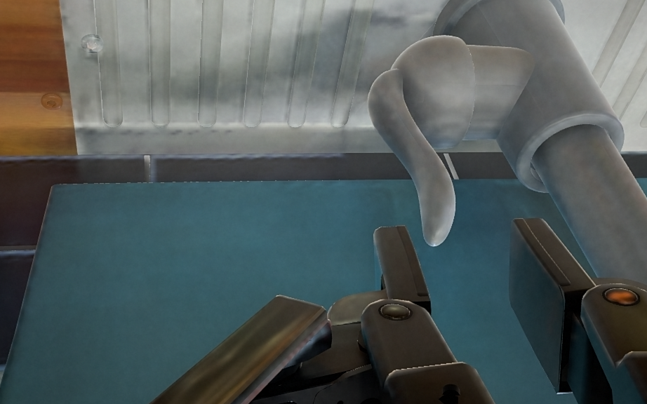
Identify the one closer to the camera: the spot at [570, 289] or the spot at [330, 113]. the spot at [570, 289]
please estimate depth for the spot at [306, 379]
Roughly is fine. approximately 0.12 m
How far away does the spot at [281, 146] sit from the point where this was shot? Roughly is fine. approximately 0.31 m
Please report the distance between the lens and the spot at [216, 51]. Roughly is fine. approximately 0.27 m
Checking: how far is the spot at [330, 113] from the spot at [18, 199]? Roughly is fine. approximately 0.13 m
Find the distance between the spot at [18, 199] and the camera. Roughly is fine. approximately 0.28 m
